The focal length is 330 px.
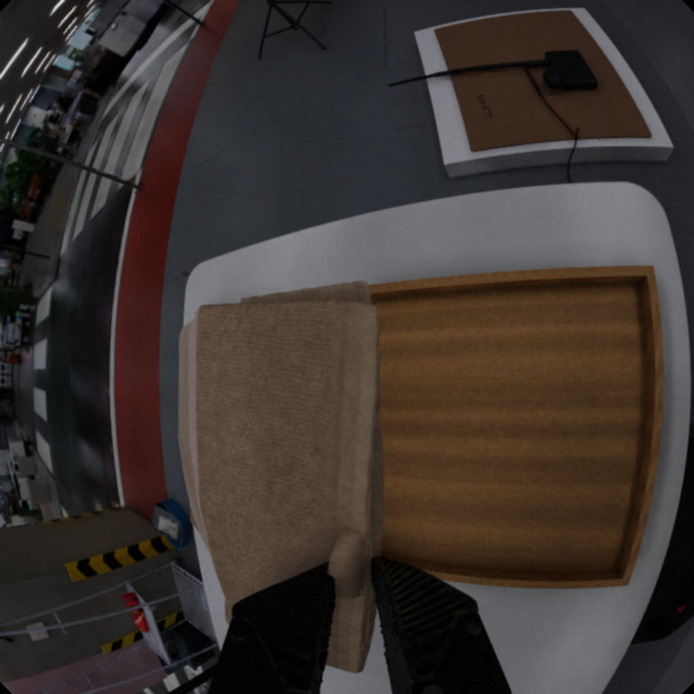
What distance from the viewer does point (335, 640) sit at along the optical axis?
11.5cm

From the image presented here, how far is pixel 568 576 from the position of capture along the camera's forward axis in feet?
0.614

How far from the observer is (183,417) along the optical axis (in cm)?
24.6

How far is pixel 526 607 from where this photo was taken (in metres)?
0.211

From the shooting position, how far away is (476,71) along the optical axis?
900 millimetres

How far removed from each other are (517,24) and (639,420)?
1.631m

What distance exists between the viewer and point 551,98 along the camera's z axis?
2.524 ft

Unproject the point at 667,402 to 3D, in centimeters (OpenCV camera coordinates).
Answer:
(25.9, 4.5, 17.7)

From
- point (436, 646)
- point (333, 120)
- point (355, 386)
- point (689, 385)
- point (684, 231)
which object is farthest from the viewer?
point (333, 120)

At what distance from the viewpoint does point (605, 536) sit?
18.4cm

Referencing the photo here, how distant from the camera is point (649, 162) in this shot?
68.4 centimetres

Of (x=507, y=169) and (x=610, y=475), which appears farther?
(x=507, y=169)

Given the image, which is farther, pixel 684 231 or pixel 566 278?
pixel 684 231

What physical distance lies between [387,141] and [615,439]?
4.458 ft

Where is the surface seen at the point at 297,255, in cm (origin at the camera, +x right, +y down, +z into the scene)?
(-5.5, -10.2, 35.7)

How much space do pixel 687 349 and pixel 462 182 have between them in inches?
41.58

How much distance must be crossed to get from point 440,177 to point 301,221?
62.0 centimetres
